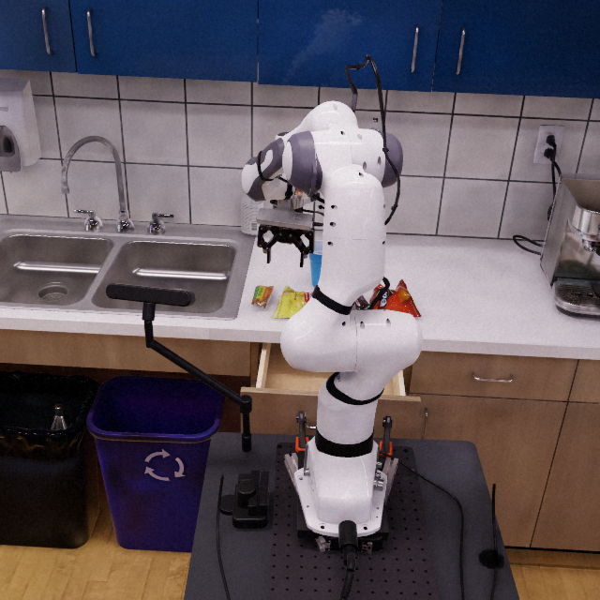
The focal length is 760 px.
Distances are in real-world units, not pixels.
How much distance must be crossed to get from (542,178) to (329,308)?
4.415 feet

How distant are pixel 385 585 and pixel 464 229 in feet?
4.566

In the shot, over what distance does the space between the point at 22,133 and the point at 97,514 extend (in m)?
1.237

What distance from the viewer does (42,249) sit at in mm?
2434

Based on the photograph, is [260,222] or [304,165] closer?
[304,165]

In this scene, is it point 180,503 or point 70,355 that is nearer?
point 70,355

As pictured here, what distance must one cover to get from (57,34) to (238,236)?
82.5 cm

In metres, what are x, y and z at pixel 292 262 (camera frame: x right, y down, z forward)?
(-0.024, -0.115, 2.304)

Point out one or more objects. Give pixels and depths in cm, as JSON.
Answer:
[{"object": "drip tray", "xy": [585, 301], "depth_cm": 206.0}]

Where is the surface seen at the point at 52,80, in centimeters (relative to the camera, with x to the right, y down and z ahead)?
(-74.9, -66.4, 229.9)

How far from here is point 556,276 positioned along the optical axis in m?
2.171

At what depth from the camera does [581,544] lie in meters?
2.334

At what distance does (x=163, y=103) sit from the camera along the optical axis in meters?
2.318

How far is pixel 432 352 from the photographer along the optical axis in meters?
2.012

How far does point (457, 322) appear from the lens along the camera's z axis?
6.654 ft

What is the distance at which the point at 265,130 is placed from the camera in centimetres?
234.6

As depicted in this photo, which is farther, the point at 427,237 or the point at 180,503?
the point at 427,237

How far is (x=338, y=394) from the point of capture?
1.392 metres
